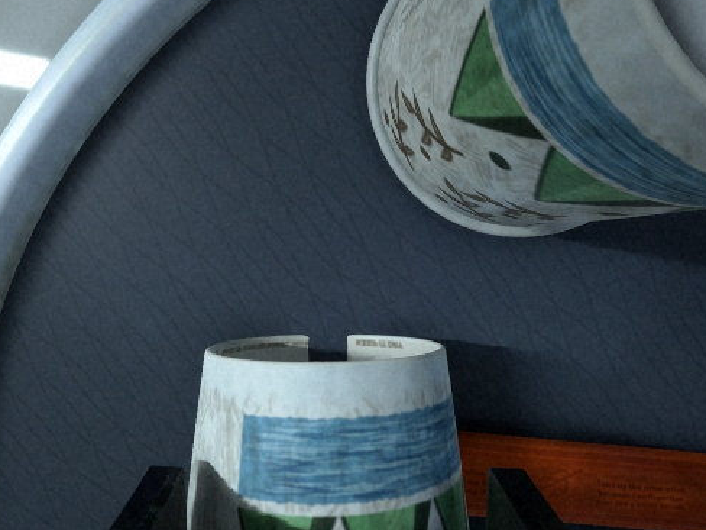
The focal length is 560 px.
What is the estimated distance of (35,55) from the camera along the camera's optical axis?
0.574ft

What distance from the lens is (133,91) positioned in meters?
0.158

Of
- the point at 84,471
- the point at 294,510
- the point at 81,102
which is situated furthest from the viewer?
the point at 84,471

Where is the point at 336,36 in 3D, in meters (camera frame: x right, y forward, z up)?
(-0.005, 0.158, 0.065)

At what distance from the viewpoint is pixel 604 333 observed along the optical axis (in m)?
0.172

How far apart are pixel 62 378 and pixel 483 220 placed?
13.4 centimetres

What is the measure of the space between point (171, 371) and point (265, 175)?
0.066 meters

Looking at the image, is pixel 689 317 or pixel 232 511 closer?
pixel 232 511

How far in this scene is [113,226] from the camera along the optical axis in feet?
0.538

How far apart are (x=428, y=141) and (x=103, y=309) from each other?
10.9 cm

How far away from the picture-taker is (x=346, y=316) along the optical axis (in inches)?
6.66

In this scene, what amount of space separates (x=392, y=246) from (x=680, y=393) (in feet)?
0.319

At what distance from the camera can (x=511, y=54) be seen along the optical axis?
0.240 ft

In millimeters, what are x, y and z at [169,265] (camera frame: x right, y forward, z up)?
(-55, 166, 0)

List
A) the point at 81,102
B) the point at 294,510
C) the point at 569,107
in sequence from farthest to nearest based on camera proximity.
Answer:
the point at 81,102 > the point at 294,510 > the point at 569,107

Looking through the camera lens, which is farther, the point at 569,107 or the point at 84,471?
the point at 84,471

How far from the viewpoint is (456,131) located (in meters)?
0.106

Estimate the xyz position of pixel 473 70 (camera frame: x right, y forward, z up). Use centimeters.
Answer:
(1.8, 8.6, 3.0)

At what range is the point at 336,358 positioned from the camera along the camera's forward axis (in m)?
0.171

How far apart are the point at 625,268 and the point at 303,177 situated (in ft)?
0.323

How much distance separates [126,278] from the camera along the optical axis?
6.54 inches

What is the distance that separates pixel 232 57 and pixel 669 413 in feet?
0.549

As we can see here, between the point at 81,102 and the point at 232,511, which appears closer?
the point at 232,511
